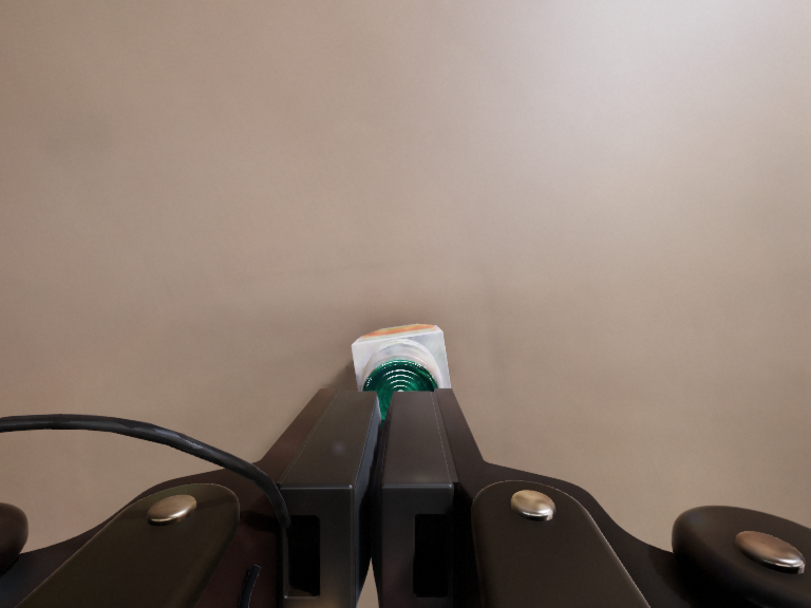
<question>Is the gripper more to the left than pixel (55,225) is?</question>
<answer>No.</answer>
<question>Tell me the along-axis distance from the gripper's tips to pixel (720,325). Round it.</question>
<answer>About 4 in.</answer>
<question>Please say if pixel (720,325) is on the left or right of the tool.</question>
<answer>Right.</answer>
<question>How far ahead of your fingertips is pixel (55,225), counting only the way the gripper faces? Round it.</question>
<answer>About 4 in.</answer>
